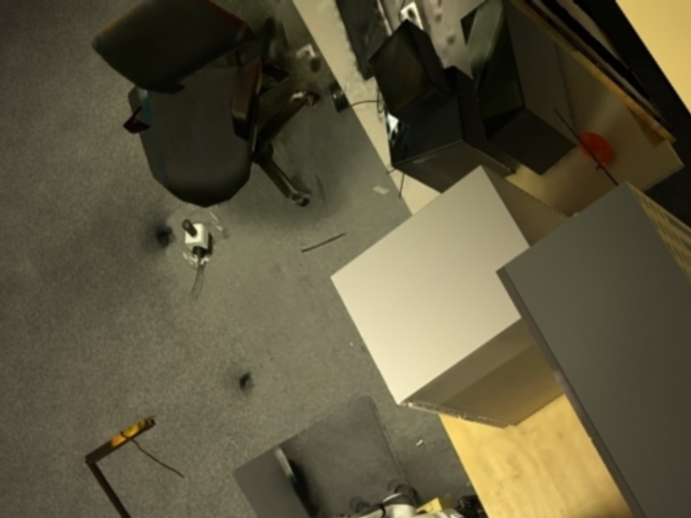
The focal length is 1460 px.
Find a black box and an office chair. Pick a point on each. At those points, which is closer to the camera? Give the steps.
Black box: pixel (415, 68), depth ≈ 396.3 cm
Office chair: pixel (202, 147), depth ≈ 529.2 cm
Comparison: 396.3 < 529.2
Answer: black box
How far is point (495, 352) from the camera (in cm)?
346.4
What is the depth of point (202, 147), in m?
5.292
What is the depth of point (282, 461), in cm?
540.0
